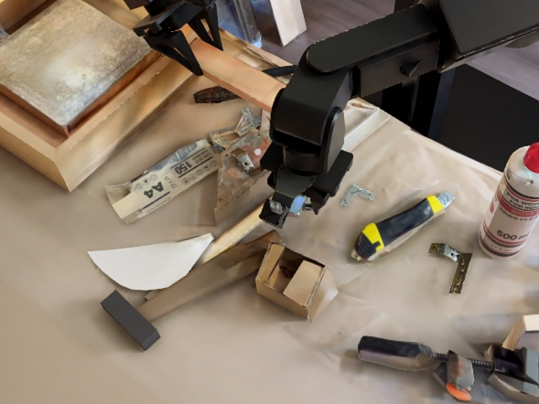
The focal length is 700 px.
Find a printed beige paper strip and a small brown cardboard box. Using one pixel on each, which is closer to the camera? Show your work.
Printed beige paper strip: at (196, 160), depth ≈ 101.8 cm
Small brown cardboard box: at (309, 297), depth ≈ 86.7 cm
Comparison: 86.7 < 101.8
Answer: small brown cardboard box
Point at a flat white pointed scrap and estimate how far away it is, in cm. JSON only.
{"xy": [157, 260], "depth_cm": 92.6}
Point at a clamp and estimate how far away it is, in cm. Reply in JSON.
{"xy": [501, 384], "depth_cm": 81.0}
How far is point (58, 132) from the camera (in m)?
1.024
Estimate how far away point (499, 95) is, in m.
1.944
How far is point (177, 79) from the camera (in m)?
1.068
